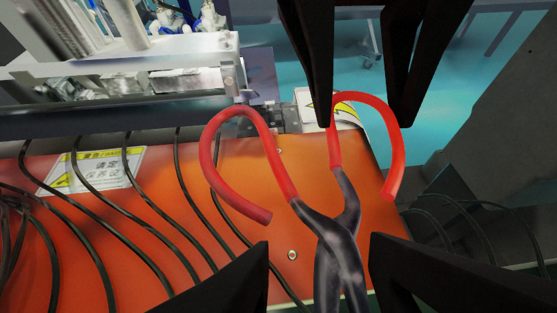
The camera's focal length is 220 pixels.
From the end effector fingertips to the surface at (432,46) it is 9.2 centimetres.
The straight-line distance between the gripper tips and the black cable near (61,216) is 21.1 centimetres.
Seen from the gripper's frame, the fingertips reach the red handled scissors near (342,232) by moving 0.9 centimetres right, 0.5 centimetres up and 0.5 centimetres forward.
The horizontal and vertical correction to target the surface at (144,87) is 17.1 centimetres left and 7.2 centimetres up.
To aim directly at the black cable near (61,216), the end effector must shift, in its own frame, down.
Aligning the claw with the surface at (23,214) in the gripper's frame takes 21.4 centimetres left and 3.1 centimetres down.
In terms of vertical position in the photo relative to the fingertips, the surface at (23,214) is further up.
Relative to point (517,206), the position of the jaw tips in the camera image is lower.
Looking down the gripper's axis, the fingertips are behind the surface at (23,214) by 9.1 centimetres.
